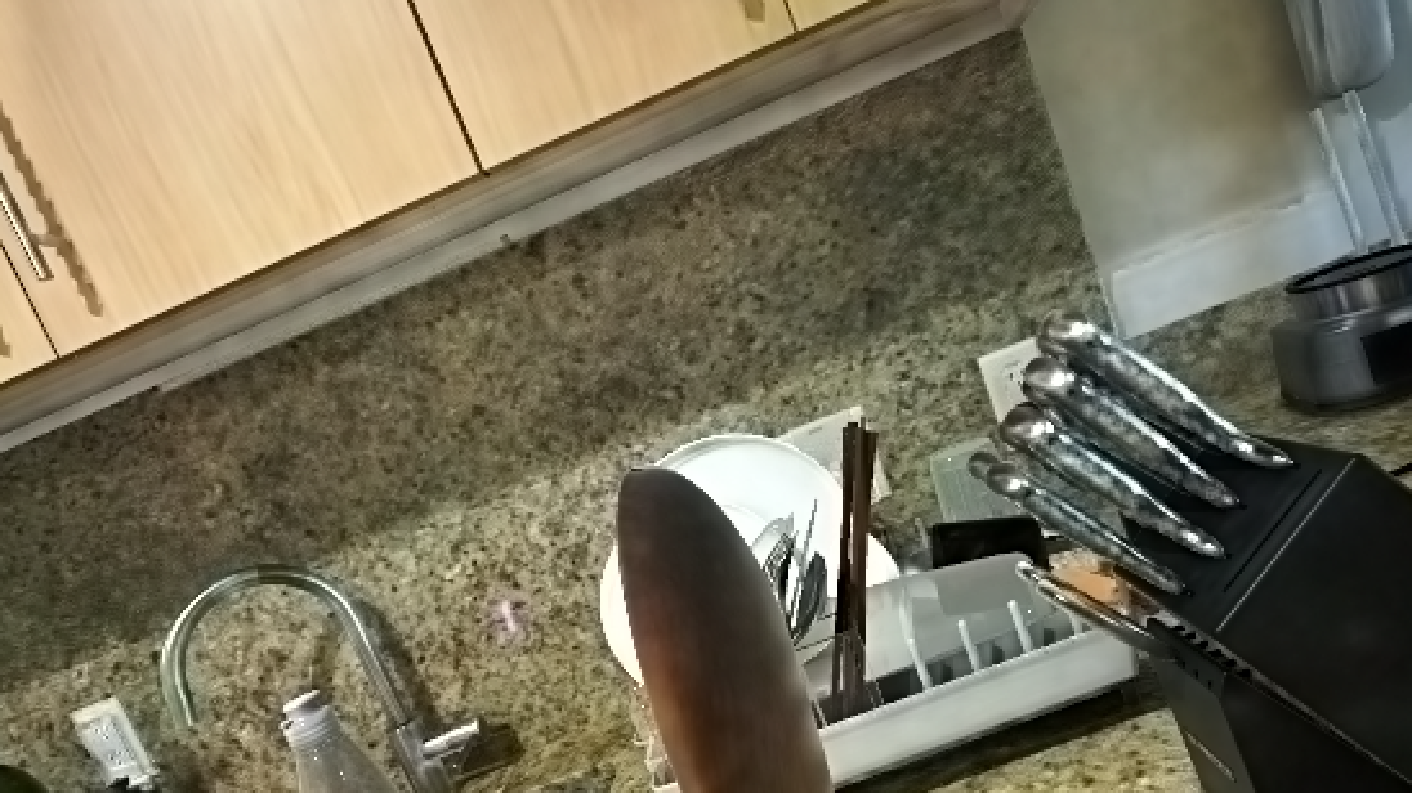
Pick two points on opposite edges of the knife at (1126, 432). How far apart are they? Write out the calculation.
Real size ≈ 13.4 cm
Edges: (1030, 363), (1233, 509)
Size in pixels = √((1233 - 1030)² + (509 - 363)²) = 250 px
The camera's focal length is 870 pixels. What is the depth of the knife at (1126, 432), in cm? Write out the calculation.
Distance from the camera = focal length × real size / size in pixels = 870 × 13.4 / 250 = 46.6 cm
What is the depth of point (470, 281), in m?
1.019
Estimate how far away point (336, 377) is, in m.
1.047
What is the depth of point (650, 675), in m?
0.111
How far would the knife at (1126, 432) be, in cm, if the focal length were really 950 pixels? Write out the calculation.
Distance from the camera = focal length × real size / size in pixels = 950 × 13.4 / 250 = 50.9 cm
